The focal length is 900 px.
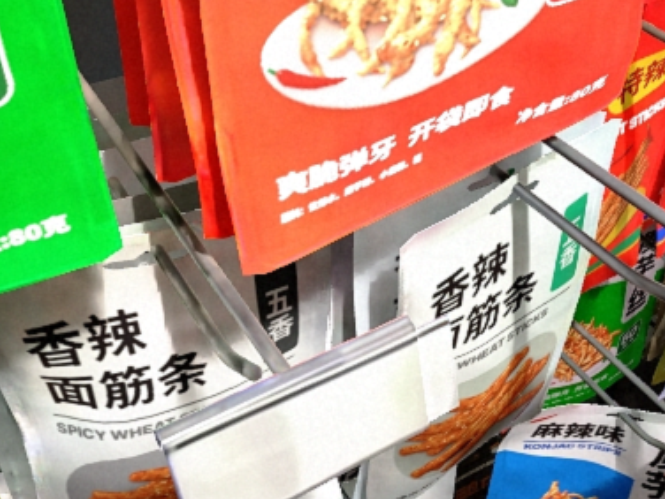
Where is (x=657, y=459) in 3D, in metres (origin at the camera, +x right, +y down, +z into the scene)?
(0.255, 0.164, 0.705)

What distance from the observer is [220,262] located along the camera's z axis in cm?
38.3

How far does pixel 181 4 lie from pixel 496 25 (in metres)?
0.098

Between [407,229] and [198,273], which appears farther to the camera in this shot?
[407,229]

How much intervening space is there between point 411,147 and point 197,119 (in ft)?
0.241

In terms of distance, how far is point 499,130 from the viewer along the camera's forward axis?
31.9cm

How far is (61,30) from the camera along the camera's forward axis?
24.1 centimetres

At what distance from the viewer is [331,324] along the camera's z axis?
45.6cm

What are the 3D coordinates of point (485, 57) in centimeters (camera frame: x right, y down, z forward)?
(5.0, -6.2, 28.6)

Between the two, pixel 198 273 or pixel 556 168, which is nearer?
pixel 198 273

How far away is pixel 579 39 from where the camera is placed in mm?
310

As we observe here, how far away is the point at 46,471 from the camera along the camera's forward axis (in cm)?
44.9

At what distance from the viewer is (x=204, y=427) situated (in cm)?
25.8

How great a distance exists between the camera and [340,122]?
27.3 centimetres

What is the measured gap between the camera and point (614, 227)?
649 millimetres

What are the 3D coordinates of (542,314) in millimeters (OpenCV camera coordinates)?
(111, 34, 472)

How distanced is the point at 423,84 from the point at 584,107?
0.096m

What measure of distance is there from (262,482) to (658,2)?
1.252 ft

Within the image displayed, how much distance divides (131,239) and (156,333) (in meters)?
0.053

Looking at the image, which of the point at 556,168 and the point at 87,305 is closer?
the point at 87,305

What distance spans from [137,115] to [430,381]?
14.4 centimetres
